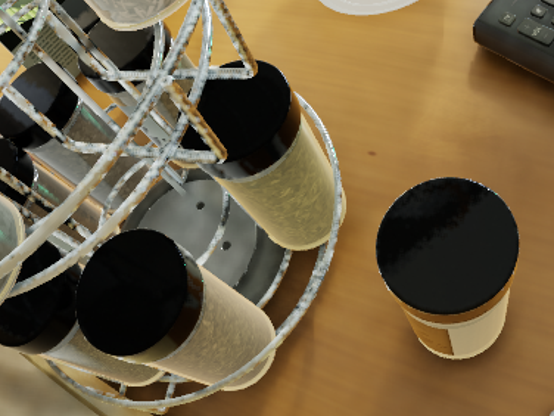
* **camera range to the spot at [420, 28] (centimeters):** 31.5
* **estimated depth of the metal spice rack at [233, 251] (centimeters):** 28.4
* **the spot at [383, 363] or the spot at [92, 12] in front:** spot at [383, 363]
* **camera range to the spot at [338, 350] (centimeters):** 25.3
